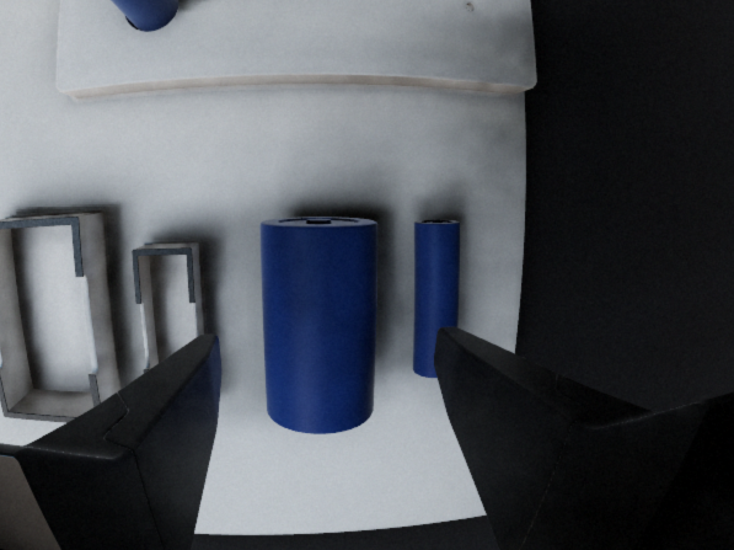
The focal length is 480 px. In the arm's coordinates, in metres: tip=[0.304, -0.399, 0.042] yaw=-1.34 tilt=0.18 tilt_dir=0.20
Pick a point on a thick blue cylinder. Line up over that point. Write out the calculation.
Thick blue cylinder: at (335, 318)
Where the gripper would land: (324, 336)
Gap right in the picture ≈ 0.003 m
Gap up in the picture ≈ 0.004 m
Picture right, in the arm's axes = (cos(yaw), sin(yaw)) = (cos(-1.34), sin(-1.34)) = (0.229, -0.973)
Picture up, in the arm's axes = (-sin(yaw), cos(yaw)) = (0.973, 0.229)
Move = gap right × picture right + gap up × picture up = 0.003 × (0.229, -0.973) + 0.004 × (0.973, 0.229) = (0.005, -0.002) m
Target = tip + move = (0.304, -0.399) + (0.005, -0.002) = (0.309, -0.401) m
Distance to move = √(0.005² + (-0.002)²) = 0.005 m
Lined up before moving (within 0.02 m)? 0.005 < 0.02, so yes
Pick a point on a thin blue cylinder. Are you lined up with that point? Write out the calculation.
Thin blue cylinder: at (430, 259)
Where the gripper would land: (324, 336)
Gap right in the picture ≈ 0.034 m
Gap up in the picture ≈ 0.016 m
Picture right, in the arm's axes = (cos(yaw), sin(yaw)) = (cos(-1.34), sin(-1.34)) = (0.229, -0.973)
Picture up, in the arm's axes = (-sin(yaw), cos(yaw)) = (0.973, 0.229)
Move = gap right × picture right + gap up × picture up = 0.034 × (0.229, -0.973) + 0.016 × (0.973, 0.229) = (0.023, -0.029) m
Target = tip + move = (0.304, -0.399) + (0.023, -0.029) = (0.327, -0.428) m
Distance to move = √(0.023² + (-0.029)²) = 0.037 m
Lined up (within 0.02 m)? 0.037 ≥ 0.02, so no
